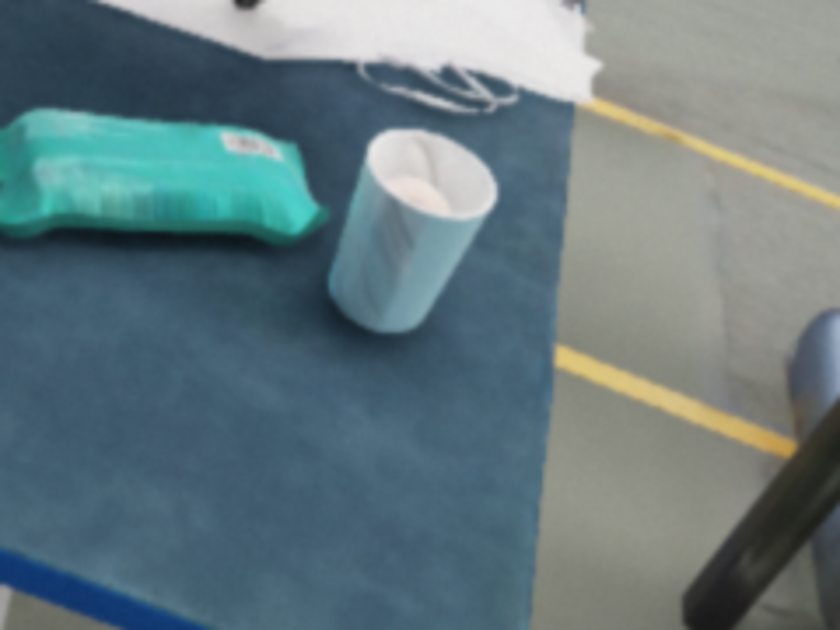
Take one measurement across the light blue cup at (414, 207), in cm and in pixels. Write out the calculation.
Physical span ≈ 12.0 cm
Edge pixels: (357, 323), (448, 140)
Span in the image = √((448 − 357)² + (323 − 140)²) = 204 px
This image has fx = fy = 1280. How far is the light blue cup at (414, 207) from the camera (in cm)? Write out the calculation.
Depth = focal length × physical span ÷ span in the image = 1280 × 12.0 ÷ 204 = 75.3 cm
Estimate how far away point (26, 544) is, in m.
0.576
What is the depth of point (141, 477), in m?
0.624
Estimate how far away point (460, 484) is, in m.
0.683
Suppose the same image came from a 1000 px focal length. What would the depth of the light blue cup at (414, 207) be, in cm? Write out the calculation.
Depth = focal length × physical span ÷ span in the image = 1000 × 12.0 ÷ 204 = 58.8 cm
